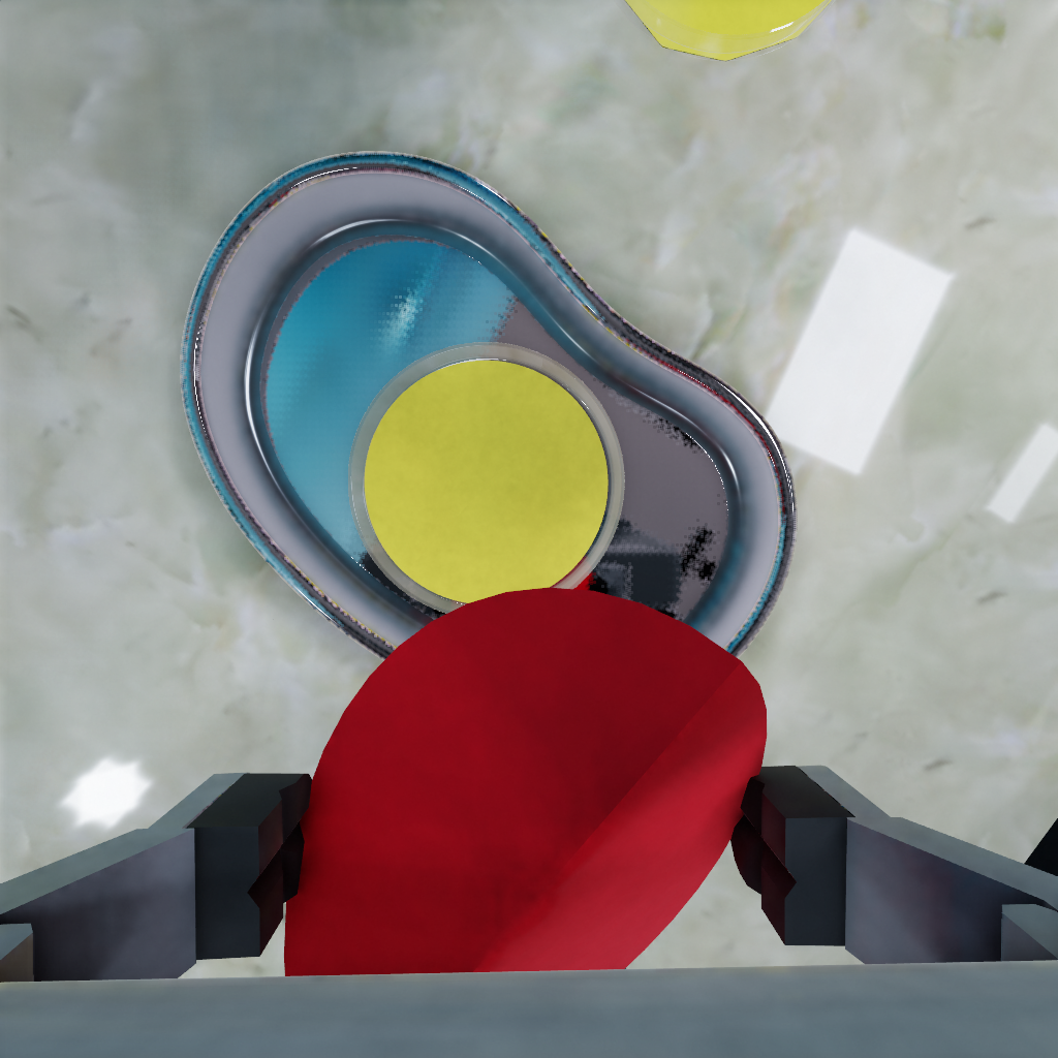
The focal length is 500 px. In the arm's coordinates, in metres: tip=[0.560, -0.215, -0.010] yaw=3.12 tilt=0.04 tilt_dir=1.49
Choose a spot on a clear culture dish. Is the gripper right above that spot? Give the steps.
Clear culture dish: pixel (393, 393)
Going straight down, the gripper lands at: (521, 653)
Offset right in the picture ≈ -0.040 m
Offset up in the picture ≈ 0.085 m
Picture right, in the arm's axes = (cos(yaw), sin(yaw)) = (cos(3.12), sin(3.12)) = (-1.000, 0.022)
Picture up, in the arm's axes = (-sin(yaw), cos(yaw)) = (-0.022, -1.000)
Move = offset right · picture right + offset up · picture up = -0.040 · (-1.000, 0.022) + 0.085 · (-0.022, -1.000) = (0.038, -0.086) m
Target = tip + move = (0.560, -0.215) + (0.038, -0.086) = (0.598, -0.301) m
Distance to move = √(0.038² + (-0.086)²) = 0.094 m
Lined up (within 0.02 m)? 0.094 ≥ 0.02, so no
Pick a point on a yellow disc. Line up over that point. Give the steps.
Yellow disc: pixel (464, 494)
Going straight down, the gripper lands at: (521, 653)
Offset right in the picture ≈ -0.019 m
Offset up in the picture ≈ 0.055 m
Picture right, in the arm's axes = (cos(yaw), sin(yaw)) = (cos(3.12), sin(3.12)) = (-1.000, 0.022)
Picture up, in the arm's axes = (-sin(yaw), cos(yaw)) = (-0.022, -1.000)
Move = offset right · picture right + offset up · picture up = -0.019 · (-1.000, 0.022) + 0.055 · (-0.022, -1.000) = (0.018, -0.055) m
Target = tip + move = (0.560, -0.215) + (0.018, -0.055) = (0.578, -0.270) m
Distance to move = √(0.018² + (-0.055)²) = 0.058 m
Lined up before the move (within 0.02 m)? 0.058 ≥ 0.02, so no
